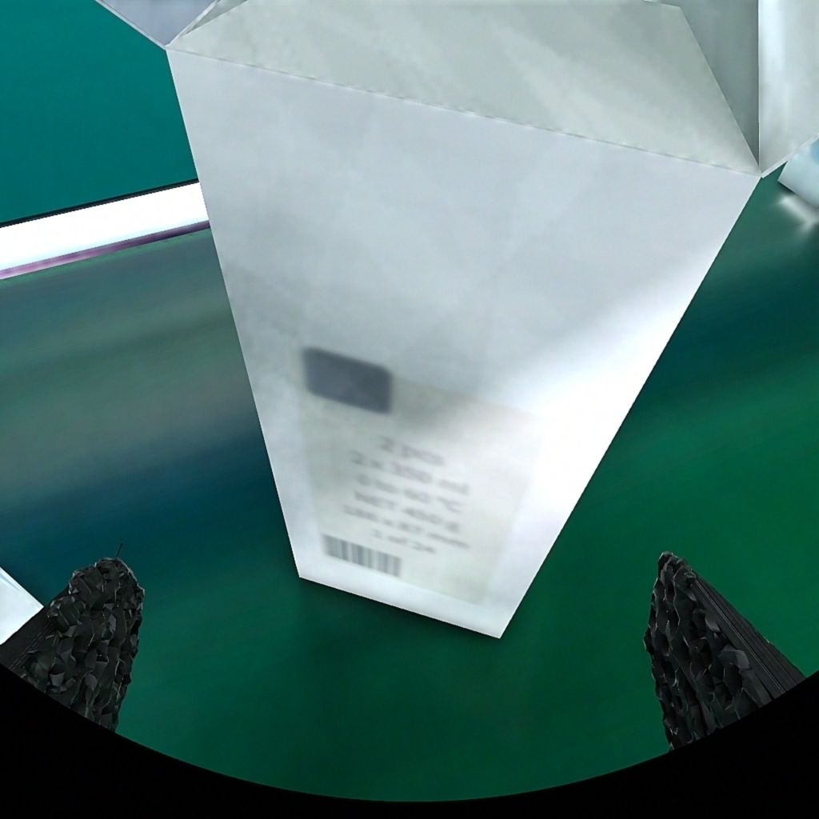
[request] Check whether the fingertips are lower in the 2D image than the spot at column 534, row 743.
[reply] nope
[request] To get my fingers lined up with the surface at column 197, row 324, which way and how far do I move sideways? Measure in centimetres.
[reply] left 11 centimetres
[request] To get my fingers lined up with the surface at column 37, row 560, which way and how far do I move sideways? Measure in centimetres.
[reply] left 16 centimetres
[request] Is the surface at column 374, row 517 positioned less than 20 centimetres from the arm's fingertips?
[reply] yep
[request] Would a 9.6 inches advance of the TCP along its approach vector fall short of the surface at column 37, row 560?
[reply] nope
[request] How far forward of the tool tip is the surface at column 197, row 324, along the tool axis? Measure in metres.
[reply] 0.23 metres
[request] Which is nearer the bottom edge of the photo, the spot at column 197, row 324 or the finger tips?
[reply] the finger tips
